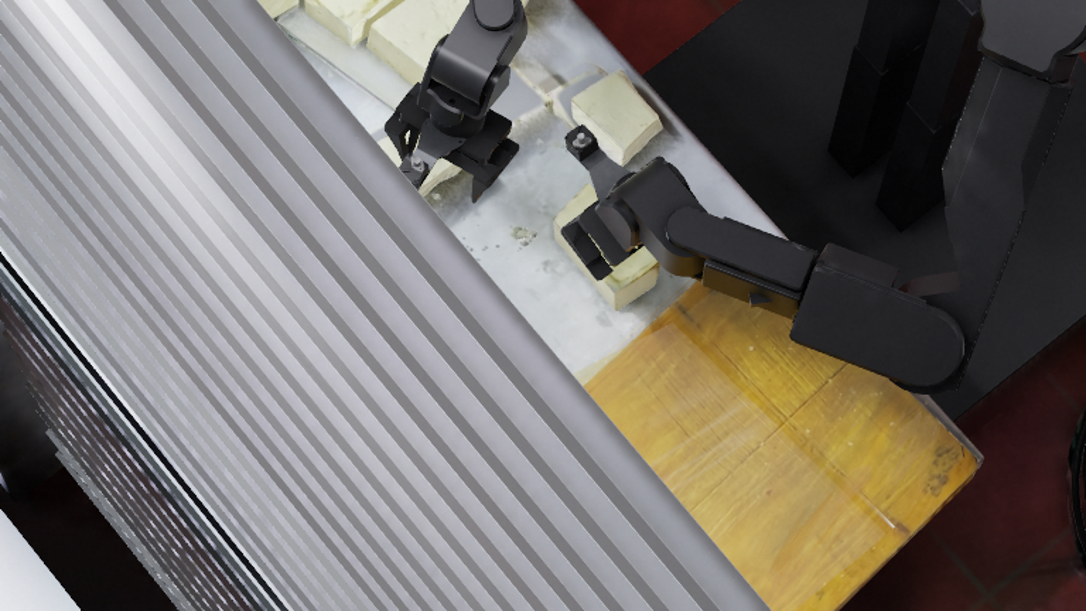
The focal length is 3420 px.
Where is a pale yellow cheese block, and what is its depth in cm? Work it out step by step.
Position in the image: (601, 103)
Edges: (590, 86), (644, 145)
Span in the image = √((644 − 590)² + (145 − 86)²) = 80 px
Physical span ≈ 8.8 cm
Distance = focal length × physical span / span in the image = 3420 × 8.8 / 80 = 376.2 cm
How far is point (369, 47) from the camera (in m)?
3.78
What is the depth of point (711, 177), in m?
3.76
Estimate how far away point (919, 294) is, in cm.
335.2
